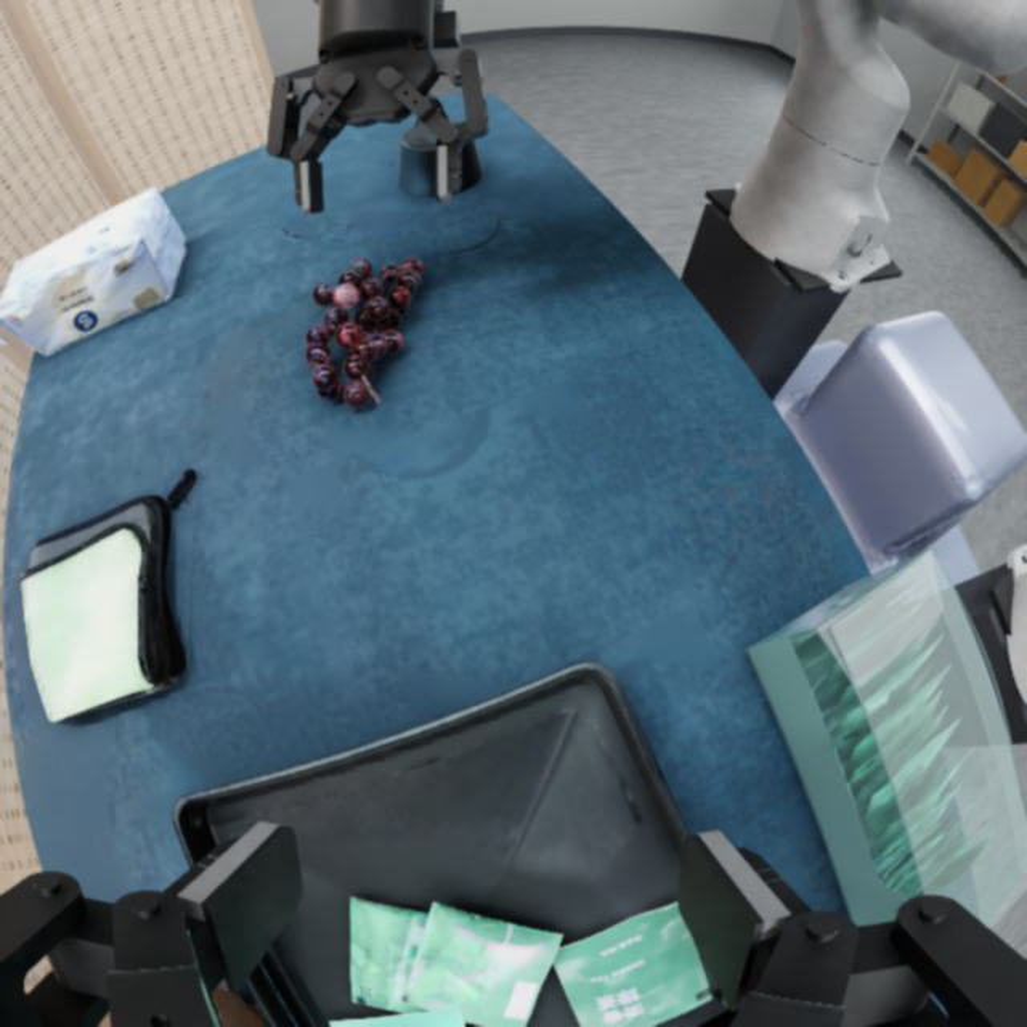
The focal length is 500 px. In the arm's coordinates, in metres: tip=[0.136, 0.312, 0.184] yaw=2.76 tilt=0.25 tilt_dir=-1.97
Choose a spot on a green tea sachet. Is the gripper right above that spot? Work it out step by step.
Green tea sachet: pixel (379, 978)
Going straight down, the gripper lands at: (501, 771)
Error right in the picture ≈ -0.073 m
Error up in the picture ≈ -0.141 m
Picture right, in the arm's axes = (cos(yaw), sin(yaw)) = (cos(2.76), sin(2.76)) = (-0.928, 0.372)
Picture up, in the arm's axes = (-sin(yaw), cos(yaw)) = (-0.372, -0.928)
Move = error right * picture right + error up * picture up = -0.073 * (-0.928, 0.372) + (-0.141) * (-0.372, -0.928) = (0.120, 0.104) m
Goal = tip + move = (0.136, 0.312) + (0.120, 0.104) = (0.256, 0.416) m
Distance to move = sqrt(0.120^2 + 0.104^2) = 0.159 m
Lined up (within 0.02 m)? 0.159 >= 0.02, so no
